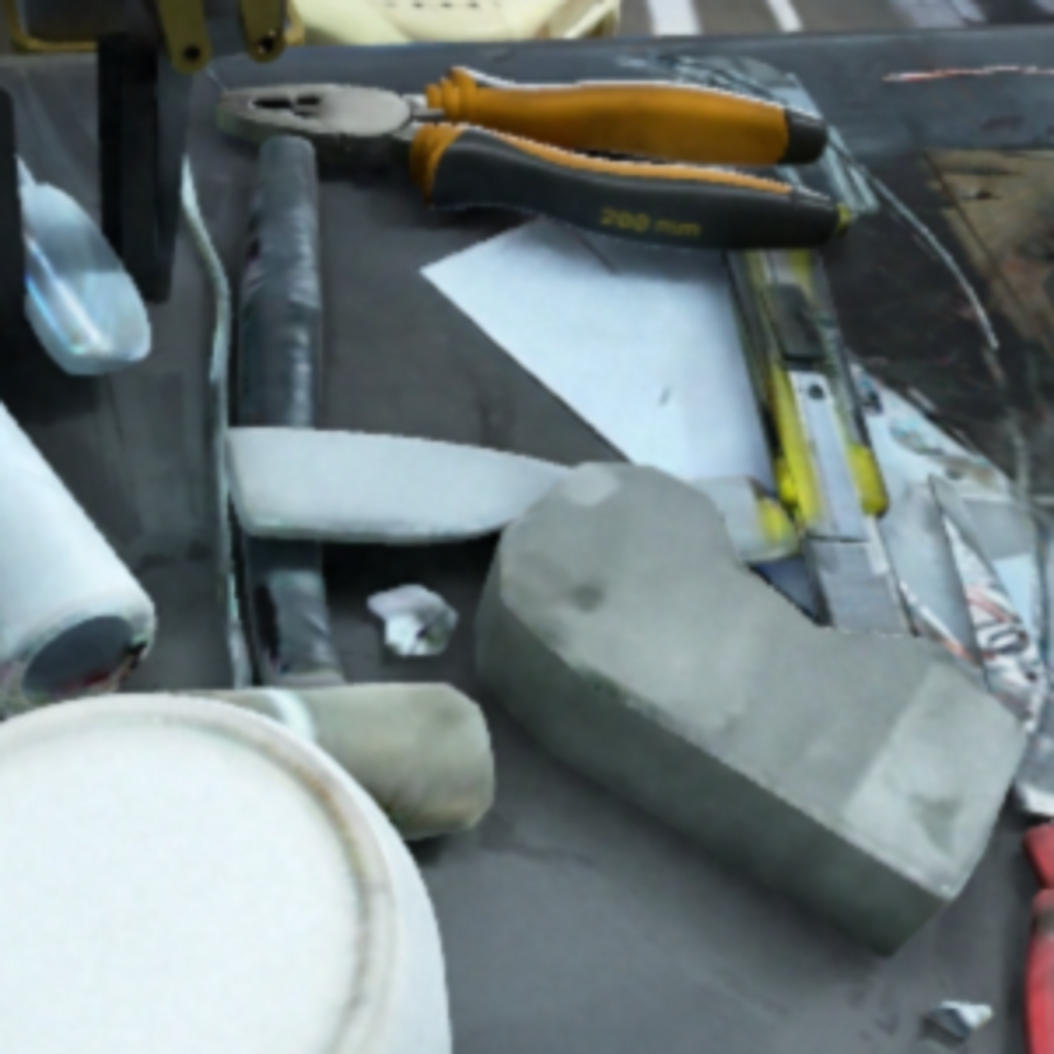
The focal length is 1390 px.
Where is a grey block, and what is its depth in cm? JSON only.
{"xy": [894, 775], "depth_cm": 29.0}
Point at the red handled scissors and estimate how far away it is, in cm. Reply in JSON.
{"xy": [1048, 754], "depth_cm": 33.2}
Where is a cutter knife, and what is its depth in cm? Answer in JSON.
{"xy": [849, 562], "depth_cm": 35.1}
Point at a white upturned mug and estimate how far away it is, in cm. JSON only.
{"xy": [75, 954], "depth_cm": 16.3}
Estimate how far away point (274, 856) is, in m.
0.174
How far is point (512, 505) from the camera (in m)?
0.335
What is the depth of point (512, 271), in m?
0.420
